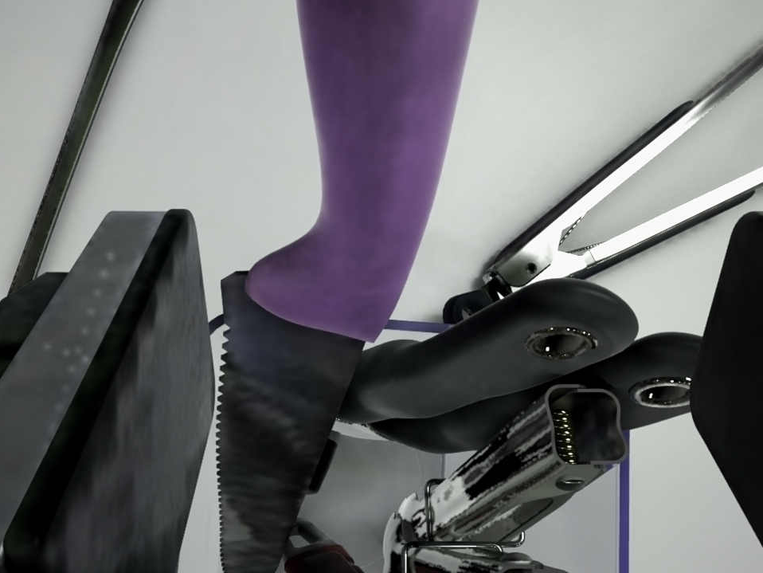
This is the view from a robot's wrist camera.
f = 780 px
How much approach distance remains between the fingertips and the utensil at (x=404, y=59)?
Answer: Close to 1.9 inches.
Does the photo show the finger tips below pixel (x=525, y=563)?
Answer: No.
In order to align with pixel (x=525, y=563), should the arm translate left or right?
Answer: Pixel (x=525, y=563)? right.
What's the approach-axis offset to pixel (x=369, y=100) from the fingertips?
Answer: 2.0 inches from the fingertips.
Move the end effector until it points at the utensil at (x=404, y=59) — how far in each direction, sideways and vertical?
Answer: 0.1 inches left and 0.4 inches up to line up with the utensil at (x=404, y=59).
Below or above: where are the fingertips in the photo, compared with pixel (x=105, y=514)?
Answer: In the photo, the fingertips are above pixel (x=105, y=514).
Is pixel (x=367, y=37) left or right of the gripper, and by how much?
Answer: 0.3 inches left, approximately.
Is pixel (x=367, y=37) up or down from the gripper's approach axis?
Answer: For pointing at pixel (x=367, y=37), the required vertical shift in gripper coordinates is up.
